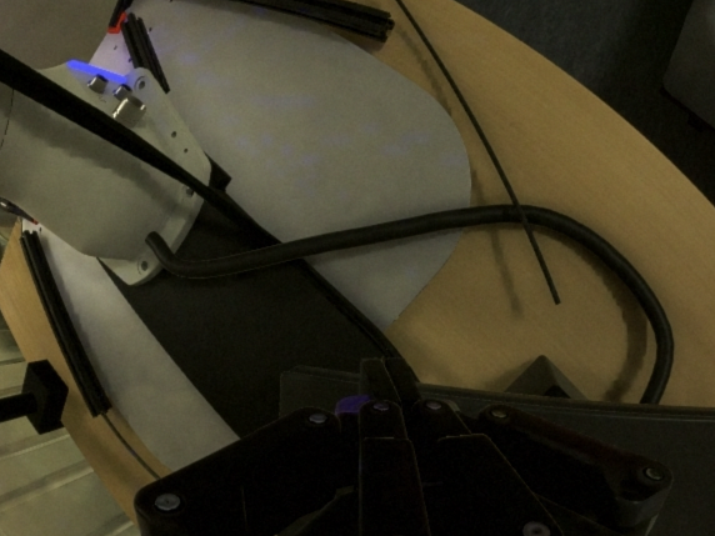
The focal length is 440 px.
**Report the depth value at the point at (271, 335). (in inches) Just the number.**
13.0

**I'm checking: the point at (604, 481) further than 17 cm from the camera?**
no

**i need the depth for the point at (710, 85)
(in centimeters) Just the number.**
59.6

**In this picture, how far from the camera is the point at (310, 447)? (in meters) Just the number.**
0.102

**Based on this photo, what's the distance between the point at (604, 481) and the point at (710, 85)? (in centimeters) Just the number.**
88.2

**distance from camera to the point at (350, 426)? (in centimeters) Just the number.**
11.8

